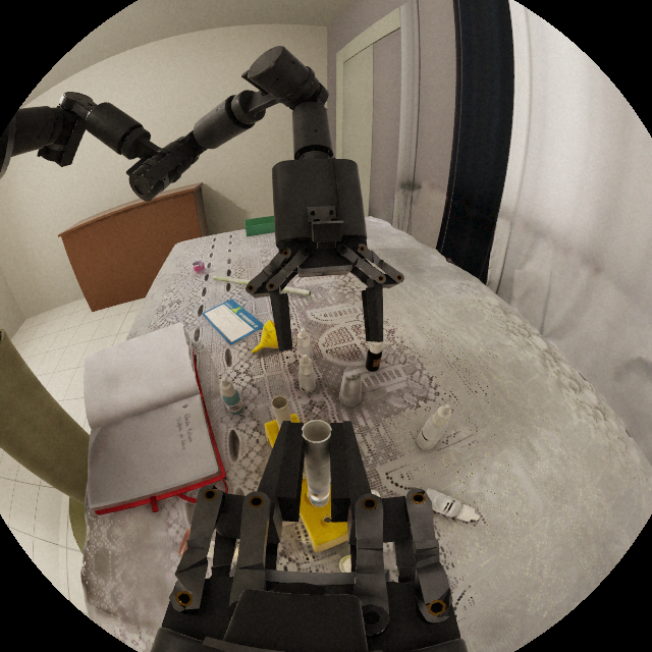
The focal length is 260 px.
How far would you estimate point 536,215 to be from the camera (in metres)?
0.51

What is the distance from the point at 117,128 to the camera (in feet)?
0.85

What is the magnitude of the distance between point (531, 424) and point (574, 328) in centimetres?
40.4

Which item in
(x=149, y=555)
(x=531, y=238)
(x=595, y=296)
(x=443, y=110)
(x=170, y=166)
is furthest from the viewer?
(x=443, y=110)

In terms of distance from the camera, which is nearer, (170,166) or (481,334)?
(170,166)

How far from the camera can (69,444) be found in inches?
10.39

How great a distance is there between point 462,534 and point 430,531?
0.24 metres

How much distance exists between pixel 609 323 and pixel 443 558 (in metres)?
0.62

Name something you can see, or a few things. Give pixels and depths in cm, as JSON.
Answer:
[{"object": "small beaker", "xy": [347, 398], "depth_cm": 34.5}, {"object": "open notebook", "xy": [169, 424], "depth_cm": 30.0}, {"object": "white dropper bottle", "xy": [441, 502], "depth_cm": 21.8}, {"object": "long green box", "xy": [264, 223], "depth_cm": 91.4}, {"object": "blue white card", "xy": [241, 327], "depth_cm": 48.8}]

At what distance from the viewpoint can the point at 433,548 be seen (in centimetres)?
5.9

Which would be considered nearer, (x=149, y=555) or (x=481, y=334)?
(x=149, y=555)

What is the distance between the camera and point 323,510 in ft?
0.65

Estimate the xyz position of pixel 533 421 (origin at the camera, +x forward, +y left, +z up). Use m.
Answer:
(0.303, -0.333, -0.153)

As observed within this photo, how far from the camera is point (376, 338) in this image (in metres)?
0.25

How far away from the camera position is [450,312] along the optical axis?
1.750 feet

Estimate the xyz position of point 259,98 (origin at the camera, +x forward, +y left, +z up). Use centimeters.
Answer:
(25.5, 9.3, 31.8)

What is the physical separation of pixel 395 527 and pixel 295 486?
1.81 inches

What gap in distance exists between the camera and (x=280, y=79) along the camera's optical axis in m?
0.20
